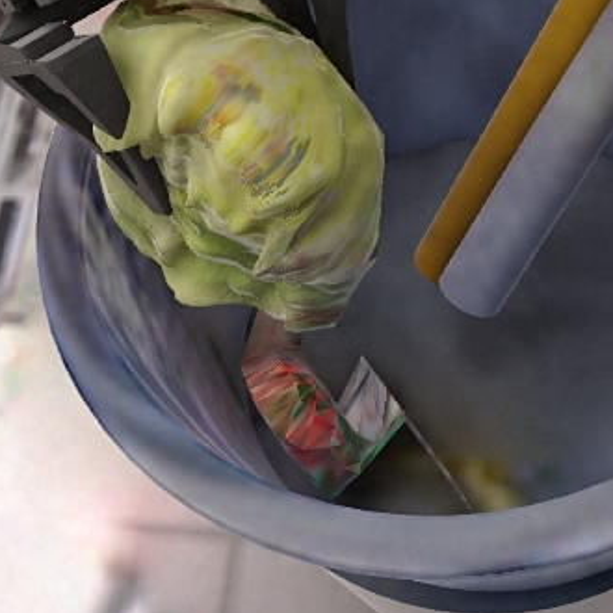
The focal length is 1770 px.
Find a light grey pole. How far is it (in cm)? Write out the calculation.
Location: (495, 275)
Edge pixels: (550, 98), (610, 137)
Span in the image = √((610 − 550)² + (137 − 98)²) = 72 px
Actual span ≈ 2.8 cm
Depth = focal length × actual span ÷ span in the image = 1770 × 2.8 ÷ 72 = 68.8 cm
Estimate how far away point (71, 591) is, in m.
0.907
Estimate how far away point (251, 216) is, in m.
0.592
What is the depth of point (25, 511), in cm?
94.1
